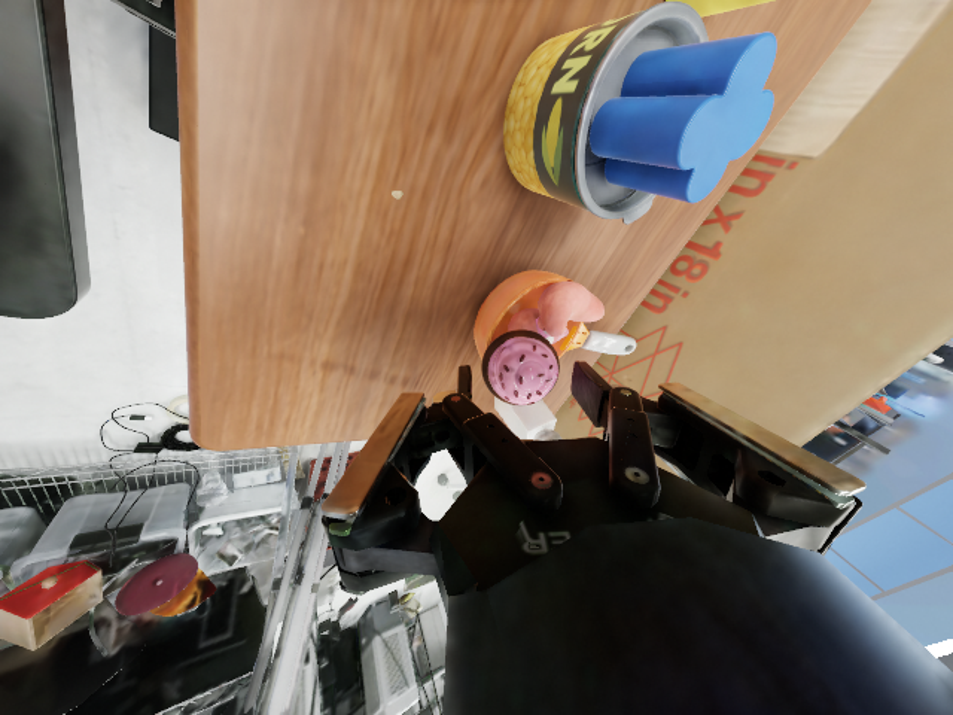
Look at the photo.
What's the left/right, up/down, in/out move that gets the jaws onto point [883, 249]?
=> 27.8 centimetres to the right, then 7.2 centimetres up, then 5.7 centimetres forward
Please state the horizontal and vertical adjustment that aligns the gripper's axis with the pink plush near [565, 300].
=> 2.8 centimetres to the right, then 4.4 centimetres up
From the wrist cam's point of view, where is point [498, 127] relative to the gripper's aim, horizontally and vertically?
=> 1.6 centimetres to the left, then 13.0 centimetres up
